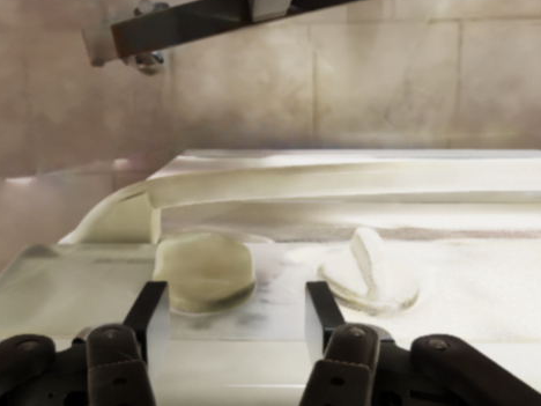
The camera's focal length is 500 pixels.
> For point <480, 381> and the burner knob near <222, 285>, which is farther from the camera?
burner knob near <222, 285>
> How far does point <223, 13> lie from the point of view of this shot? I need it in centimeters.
91.6
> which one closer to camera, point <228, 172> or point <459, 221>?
point <228, 172>
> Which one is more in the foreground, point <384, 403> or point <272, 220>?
point <384, 403>
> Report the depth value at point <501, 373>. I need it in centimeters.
11.0
